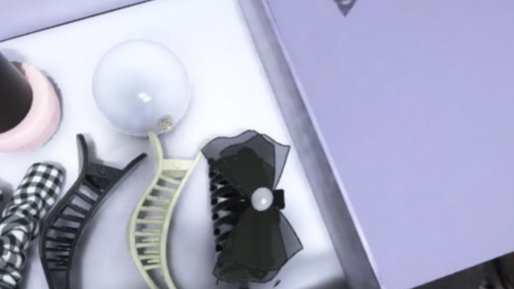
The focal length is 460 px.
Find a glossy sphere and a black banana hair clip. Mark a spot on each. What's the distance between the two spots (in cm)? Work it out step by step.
Glossy sphere: at (161, 95), depth ≈ 23.1 cm
Black banana hair clip: at (98, 173), depth ≈ 23.3 cm
Offset in the image plane ≈ 5.1 cm
Depth offset = 23.3 - 23.1 = 0.2 cm
Distance = sqrt(offset in the image plane^2 + depth offset^2) = sqrt(5.1^2 + 0.2^2) = 5.1 cm
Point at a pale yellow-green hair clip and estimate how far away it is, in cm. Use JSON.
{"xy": [166, 172], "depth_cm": 24.5}
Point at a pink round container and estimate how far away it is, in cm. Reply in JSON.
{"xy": [42, 129], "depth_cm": 24.7}
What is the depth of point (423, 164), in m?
0.156
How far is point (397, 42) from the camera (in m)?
0.161
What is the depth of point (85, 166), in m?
0.229
